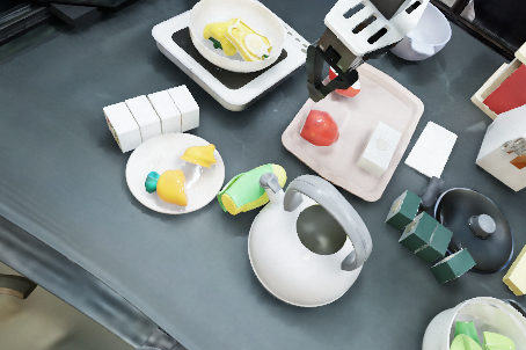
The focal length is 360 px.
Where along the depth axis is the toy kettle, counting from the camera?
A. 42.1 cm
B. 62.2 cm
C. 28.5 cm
A
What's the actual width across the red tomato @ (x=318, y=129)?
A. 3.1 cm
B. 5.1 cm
B
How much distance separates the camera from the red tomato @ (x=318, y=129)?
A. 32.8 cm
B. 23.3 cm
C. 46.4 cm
C
